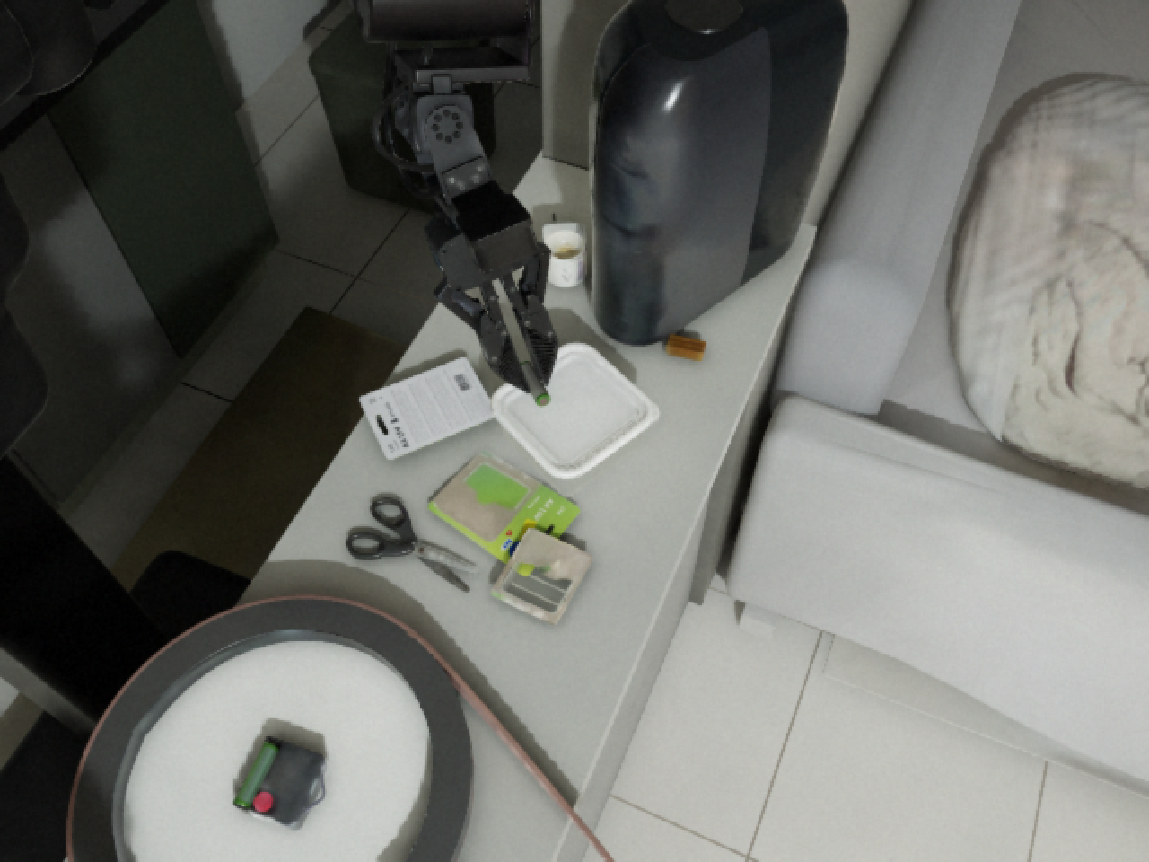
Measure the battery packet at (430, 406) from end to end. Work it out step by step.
Actual size ~ 11.5 cm
Endpoints: (373, 429), (481, 386)
Size in the image = sqrt((481 - 373)**2 + (429 - 386)**2) = 116 px
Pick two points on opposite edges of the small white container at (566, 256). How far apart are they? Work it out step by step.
Actual size ~ 7.2 cm
Endpoints: (562, 221), (570, 287)
Size in the image = sqrt((570 - 562)**2 + (287 - 221)**2) = 66 px
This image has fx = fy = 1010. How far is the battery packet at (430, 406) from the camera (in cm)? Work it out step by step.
Depth = focal length * actual size / size in the image = 1010 * 11.5 / 116 = 100.1 cm
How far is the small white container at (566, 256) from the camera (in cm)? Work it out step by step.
Depth = focal length * actual size / size in the image = 1010 * 7.2 / 66 = 110.2 cm
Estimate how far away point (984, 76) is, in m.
1.62
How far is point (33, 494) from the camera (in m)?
1.11
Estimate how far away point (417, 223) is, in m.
2.62
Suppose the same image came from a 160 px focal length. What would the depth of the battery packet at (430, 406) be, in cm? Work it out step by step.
Depth = focal length * actual size / size in the image = 160 * 11.5 / 116 = 15.9 cm
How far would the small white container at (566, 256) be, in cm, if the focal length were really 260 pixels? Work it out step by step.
Depth = focal length * actual size / size in the image = 260 * 7.2 / 66 = 28.4 cm
